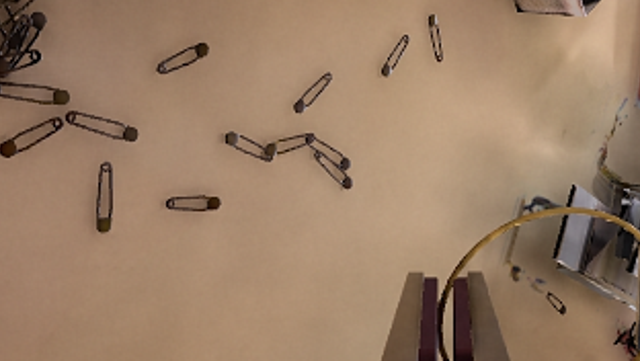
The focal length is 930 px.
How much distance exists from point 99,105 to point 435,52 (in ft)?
0.453

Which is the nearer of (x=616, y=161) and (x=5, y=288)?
(x=5, y=288)

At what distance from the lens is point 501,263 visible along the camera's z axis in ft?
1.320

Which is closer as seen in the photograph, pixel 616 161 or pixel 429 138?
pixel 429 138

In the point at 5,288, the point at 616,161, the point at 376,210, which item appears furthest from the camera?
the point at 616,161

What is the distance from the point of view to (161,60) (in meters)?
0.275

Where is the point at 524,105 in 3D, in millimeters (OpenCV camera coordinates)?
(89, -33, 398)

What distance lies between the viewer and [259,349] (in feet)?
1.034

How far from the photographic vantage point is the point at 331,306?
1.099 feet

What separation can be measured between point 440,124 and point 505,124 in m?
0.043

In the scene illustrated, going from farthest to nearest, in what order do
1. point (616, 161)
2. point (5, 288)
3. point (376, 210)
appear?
point (616, 161), point (376, 210), point (5, 288)

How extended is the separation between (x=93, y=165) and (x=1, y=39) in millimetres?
41

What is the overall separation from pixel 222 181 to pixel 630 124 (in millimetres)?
255

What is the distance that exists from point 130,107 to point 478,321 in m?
0.138

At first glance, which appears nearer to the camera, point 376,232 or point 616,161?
point 376,232

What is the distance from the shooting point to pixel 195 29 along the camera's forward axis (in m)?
0.281

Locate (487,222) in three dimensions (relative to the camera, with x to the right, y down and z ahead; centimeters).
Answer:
(7.1, 1.8, 39.1)

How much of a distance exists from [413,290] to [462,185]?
0.636ft

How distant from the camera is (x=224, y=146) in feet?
0.965

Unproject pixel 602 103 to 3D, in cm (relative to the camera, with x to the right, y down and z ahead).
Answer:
(13.8, -3.8, 44.2)

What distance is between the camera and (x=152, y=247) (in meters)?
0.282

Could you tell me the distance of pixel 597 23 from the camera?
1.412 ft

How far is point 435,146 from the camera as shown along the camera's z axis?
36.2 centimetres
